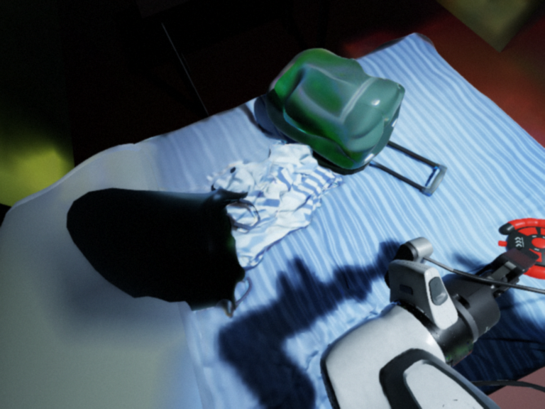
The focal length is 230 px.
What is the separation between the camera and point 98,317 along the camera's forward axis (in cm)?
68.1

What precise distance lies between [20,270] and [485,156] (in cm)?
161.8

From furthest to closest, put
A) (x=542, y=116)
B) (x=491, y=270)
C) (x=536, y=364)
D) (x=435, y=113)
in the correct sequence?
(x=542, y=116)
(x=435, y=113)
(x=536, y=364)
(x=491, y=270)

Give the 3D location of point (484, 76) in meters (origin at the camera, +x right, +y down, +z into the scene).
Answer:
(1.305, -0.789, 1.417)

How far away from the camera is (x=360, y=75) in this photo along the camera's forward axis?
66.1 centimetres

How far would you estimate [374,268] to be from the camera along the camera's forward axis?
706mm

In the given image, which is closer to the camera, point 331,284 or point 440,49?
point 331,284

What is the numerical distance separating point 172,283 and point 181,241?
129 millimetres

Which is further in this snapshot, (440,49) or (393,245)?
(440,49)

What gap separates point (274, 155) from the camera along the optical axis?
0.80 meters

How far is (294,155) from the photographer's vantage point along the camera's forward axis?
794 mm

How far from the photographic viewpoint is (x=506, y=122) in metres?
0.83

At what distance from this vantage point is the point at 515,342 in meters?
0.60

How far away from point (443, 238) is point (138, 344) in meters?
0.95

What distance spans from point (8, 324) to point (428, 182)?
1.40 m

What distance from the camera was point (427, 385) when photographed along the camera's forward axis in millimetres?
212

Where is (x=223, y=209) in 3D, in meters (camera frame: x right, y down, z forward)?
(-0.157, 0.017, 0.742)

